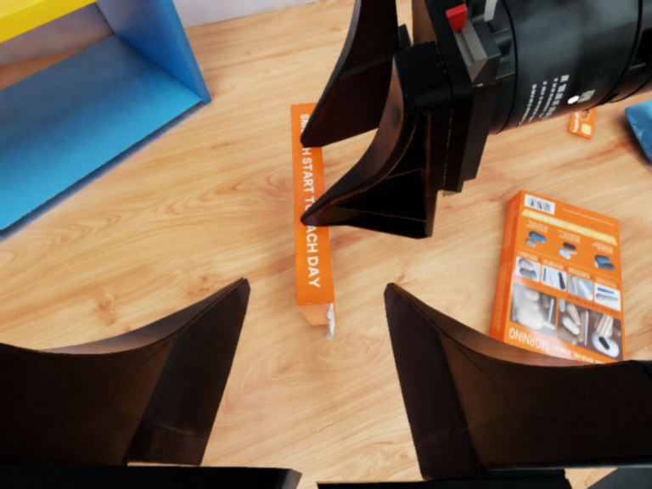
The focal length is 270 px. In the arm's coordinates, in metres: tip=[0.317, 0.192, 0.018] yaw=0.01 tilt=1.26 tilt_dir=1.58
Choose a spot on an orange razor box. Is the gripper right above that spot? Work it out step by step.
Orange razor box: pixel (317, 267)
Going straight down, the gripper lands at: (317, 291)
Offset right in the picture ≈ 0.000 m
Offset up in the picture ≈ 0.016 m
Picture right, in the arm's axes = (cos(yaw), sin(yaw)) = (cos(0.01), sin(0.01)) = (1.000, 0.010)
Picture up, in the arm's axes = (-sin(yaw), cos(yaw)) = (-0.010, 1.000)
Move = offset right × picture right + offset up × picture up = 0.000 × (1.000, 0.010) + 0.016 × (-0.010, 1.000) = (0.000, 0.016) m
Target = tip + move = (0.317, 0.192) + (0.000, 0.016) = (0.317, 0.208) m
Length of the move = √(0.000² + 0.016²) = 0.016 m
Lined up (within 0.02 m)? 0.016 < 0.02, so yes
